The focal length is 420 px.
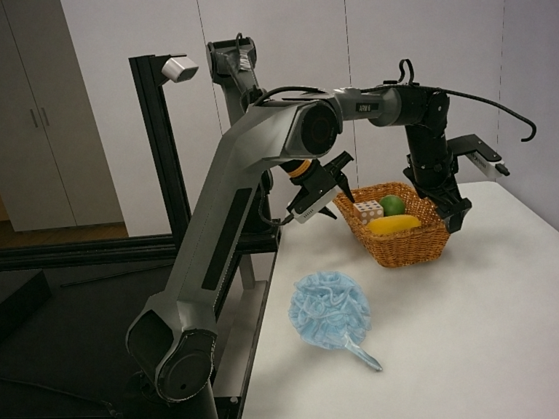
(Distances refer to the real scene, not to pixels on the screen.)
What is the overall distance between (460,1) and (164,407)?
116.3 cm

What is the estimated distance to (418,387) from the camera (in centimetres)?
56.0

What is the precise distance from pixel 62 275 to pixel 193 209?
48.0 cm

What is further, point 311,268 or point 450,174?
point 311,268

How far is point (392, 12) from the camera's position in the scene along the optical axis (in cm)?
112.1

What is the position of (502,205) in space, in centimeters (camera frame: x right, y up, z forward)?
(56.5, 1.0, 106.5)

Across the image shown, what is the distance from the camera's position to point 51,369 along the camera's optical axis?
691 millimetres

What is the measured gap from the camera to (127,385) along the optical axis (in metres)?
0.46

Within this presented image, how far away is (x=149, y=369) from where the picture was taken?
16.09 inches

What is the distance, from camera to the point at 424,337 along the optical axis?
65.0cm

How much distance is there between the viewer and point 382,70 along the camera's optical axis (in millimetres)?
1178

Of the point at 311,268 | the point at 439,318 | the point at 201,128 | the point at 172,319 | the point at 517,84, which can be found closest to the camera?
the point at 172,319

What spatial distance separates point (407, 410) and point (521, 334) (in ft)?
0.76

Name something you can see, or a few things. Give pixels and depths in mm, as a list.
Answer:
- light blue bath puff (329, 303): 623 mm

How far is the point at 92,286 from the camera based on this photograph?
37.24 inches

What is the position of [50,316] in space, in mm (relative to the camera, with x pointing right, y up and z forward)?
(-471, -219, 852)

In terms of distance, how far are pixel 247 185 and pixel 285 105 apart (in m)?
0.10

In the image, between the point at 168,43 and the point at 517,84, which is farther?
the point at 168,43
